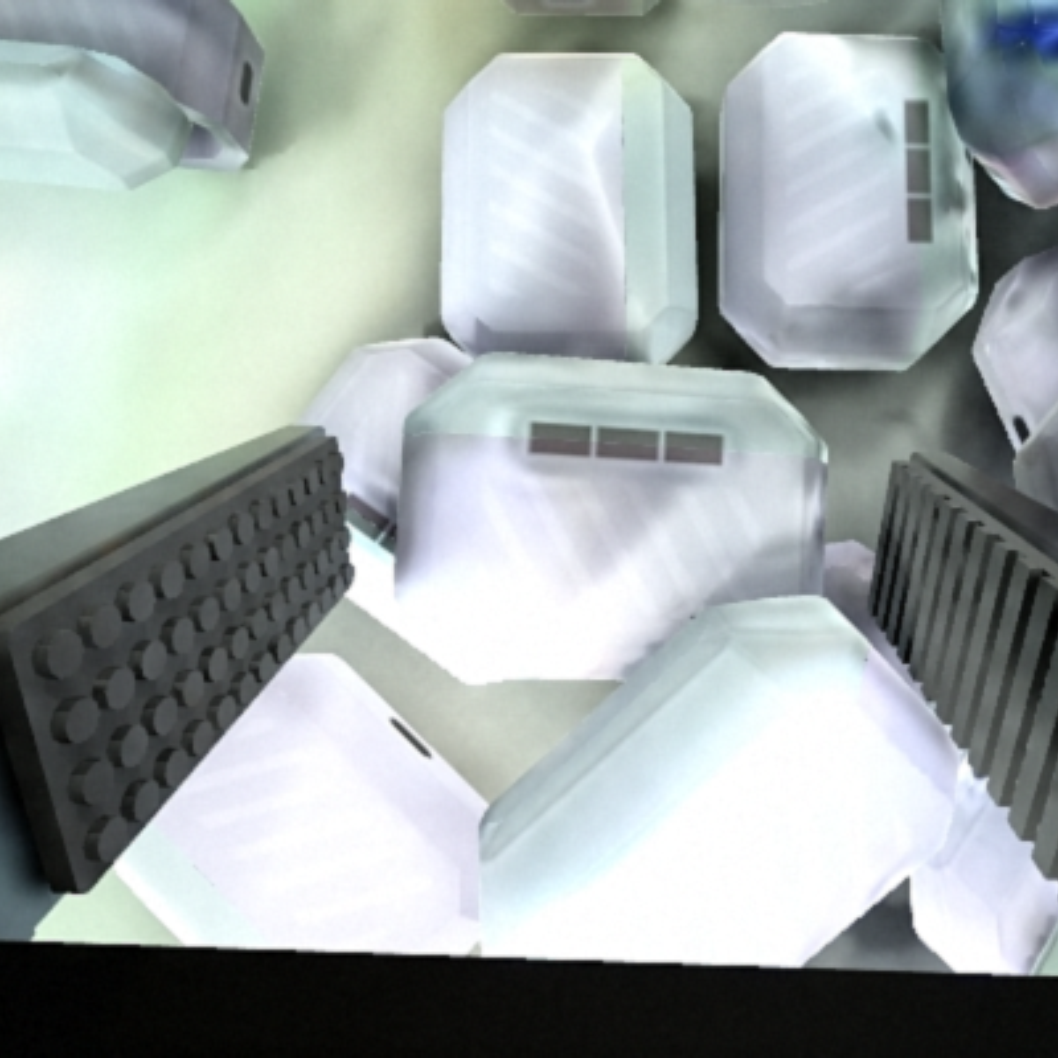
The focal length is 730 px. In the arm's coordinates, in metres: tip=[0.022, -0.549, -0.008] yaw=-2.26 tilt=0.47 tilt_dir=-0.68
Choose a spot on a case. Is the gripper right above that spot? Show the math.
Case: at (837, 199)
Going straight down, the gripper lands at: (617, 510)
Offset right in the image: about 0.034 m
Offset up in the image: about 0.054 m
Image right, in the arm's axes = (cos(yaw), sin(yaw)) = (cos(-2.26), sin(-2.26)) = (-0.636, -0.772)
Image up, in the arm's axes = (-sin(yaw), cos(yaw)) = (0.772, -0.636)
Move = offset right * image right + offset up * image up = 0.034 * (-0.636, -0.772) + 0.054 * (0.772, -0.636) = (0.020, -0.061) m
Goal = tip + move = (0.022, -0.549) + (0.020, -0.061) = (0.042, -0.610) m
Length of the move = sqrt(0.020^2 + (-0.061)^2) = 0.064 m
Lined up (within 0.02 m)? 0.064 >= 0.02, so no
